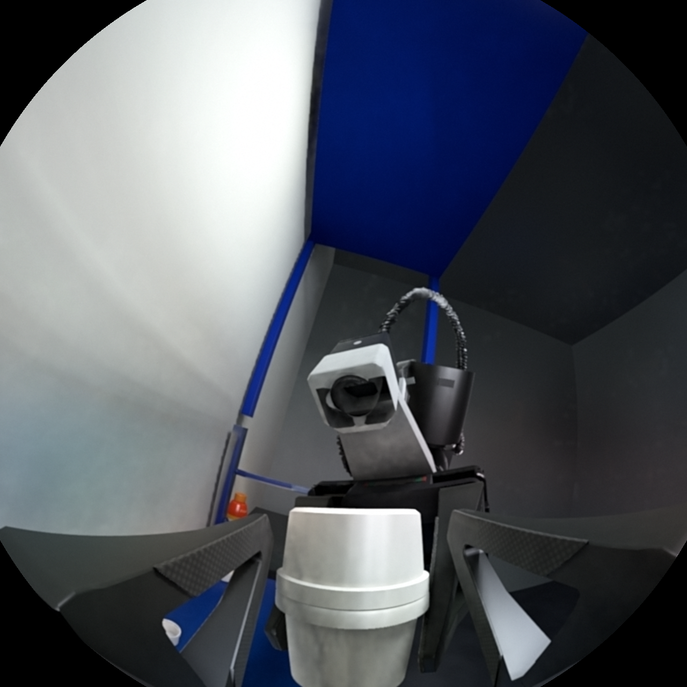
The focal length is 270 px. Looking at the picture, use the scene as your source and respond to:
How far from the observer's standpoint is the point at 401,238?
2.919 feet

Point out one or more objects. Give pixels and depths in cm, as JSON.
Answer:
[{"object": "white cup", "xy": [321, 543], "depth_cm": 6.0}]

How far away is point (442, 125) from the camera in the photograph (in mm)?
491

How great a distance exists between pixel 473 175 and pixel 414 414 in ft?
2.363

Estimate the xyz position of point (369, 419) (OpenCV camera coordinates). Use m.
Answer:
(0.012, 0.035, 0.122)

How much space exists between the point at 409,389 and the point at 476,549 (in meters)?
0.147

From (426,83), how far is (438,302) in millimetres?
596

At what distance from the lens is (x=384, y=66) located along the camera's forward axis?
15.14 inches

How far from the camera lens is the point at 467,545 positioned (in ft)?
0.200

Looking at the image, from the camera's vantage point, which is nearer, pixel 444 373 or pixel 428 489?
pixel 428 489

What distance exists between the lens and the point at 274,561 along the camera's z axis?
0.715 m

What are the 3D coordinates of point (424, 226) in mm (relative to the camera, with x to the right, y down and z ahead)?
(267, -386, 814)

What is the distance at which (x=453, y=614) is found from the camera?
6.1cm

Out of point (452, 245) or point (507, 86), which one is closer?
point (507, 86)

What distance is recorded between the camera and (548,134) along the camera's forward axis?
0.906 metres

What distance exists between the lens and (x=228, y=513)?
2.435 feet

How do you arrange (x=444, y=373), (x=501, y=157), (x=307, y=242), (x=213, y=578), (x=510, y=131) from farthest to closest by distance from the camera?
1. (x=307, y=242)
2. (x=501, y=157)
3. (x=510, y=131)
4. (x=444, y=373)
5. (x=213, y=578)

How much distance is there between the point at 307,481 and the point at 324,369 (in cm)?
194.4
